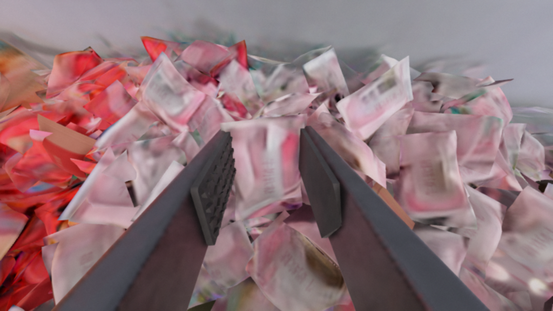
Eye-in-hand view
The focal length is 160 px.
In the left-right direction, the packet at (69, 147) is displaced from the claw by 14.3 centimeters left.
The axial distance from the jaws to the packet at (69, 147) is 3.0 centimeters.
